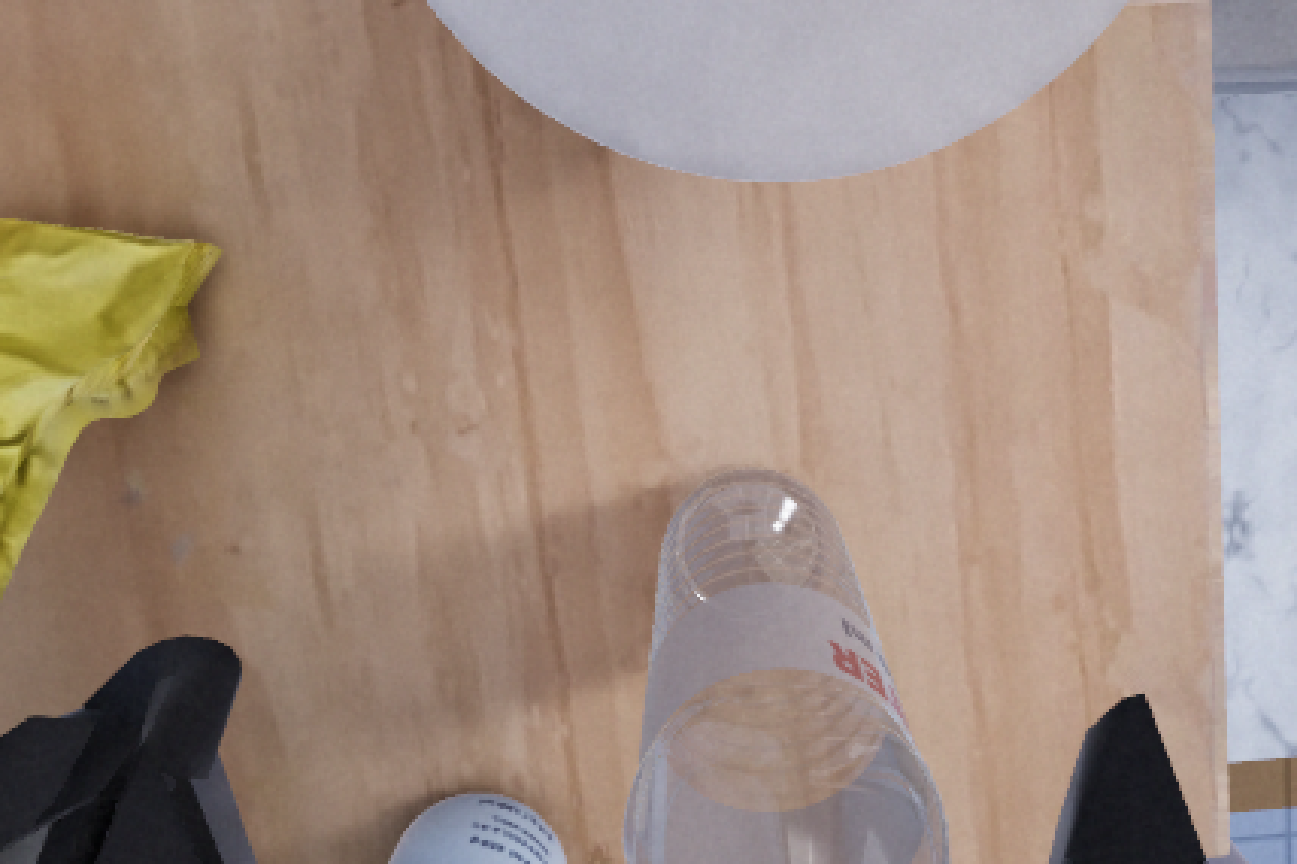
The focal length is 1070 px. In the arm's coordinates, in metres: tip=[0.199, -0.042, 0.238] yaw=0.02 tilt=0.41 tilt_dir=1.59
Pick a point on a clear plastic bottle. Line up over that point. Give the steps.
Clear plastic bottle: at (740, 856)
Spot straight below the gripper: (692, 322)
Offset right in the picture ≈ 0.011 m
Offset up in the picture ≈ -0.062 m
Picture right, in the arm's axes = (cos(yaw), sin(yaw)) = (cos(0.02), sin(0.02)) = (1.000, 0.020)
Picture up, in the arm's axes = (-sin(yaw), cos(yaw)) = (-0.020, 1.000)
Move = offset right × picture right + offset up × picture up = 0.011 × (1.000, 0.020) + (-0.062) × (-0.020, 1.000) = (0.012, -0.062) m
Goal = tip + move = (0.199, -0.042) + (0.012, -0.062) = (0.211, -0.104) m
Distance to move = √(0.012² + (-0.062)²) = 0.063 m
Lined up to begin with (within 0.02 m)? 0.063 ≥ 0.02, so no
